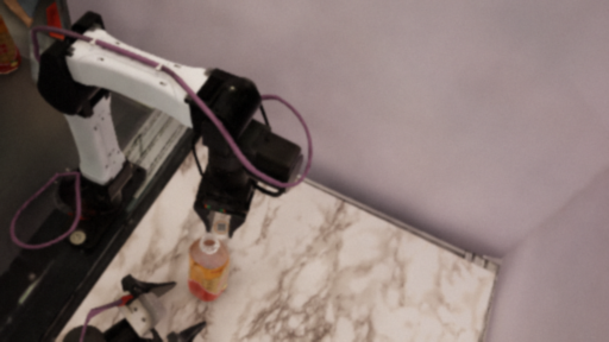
From where this photo was taken, how far away is the bottle at column 205, row 286?
Options: 968 mm | 248 mm | 1913 mm | 490 mm
968 mm

Please determine how far apart the spot at column 168, row 320 and the bottle at column 205, row 286 are.
Options: 51 mm | 107 mm
107 mm

Compute the depth of the spot at column 331, row 246 in camera coordinates.
Options: 218 mm | 378 mm | 657 mm | 1141 mm
1141 mm

quick q: the spot at column 39, row 89 under 400 mm from the cam?
Options: No | Yes
No

Tell me the distance from the camera to the spot at column 513, row 327.
Options: 997 mm | 1408 mm
997 mm

What distance separates the spot at column 351, row 190 from the camera?
Options: 5442 mm | 2608 mm | 1250 mm
1250 mm

Tell me if the spot at column 531, row 298 is nearer to the camera than 460 mm.
Options: Yes | No
No

Please report the distance between the lens and the spot at column 7, row 55.
Options: 1180 mm | 2110 mm
1180 mm

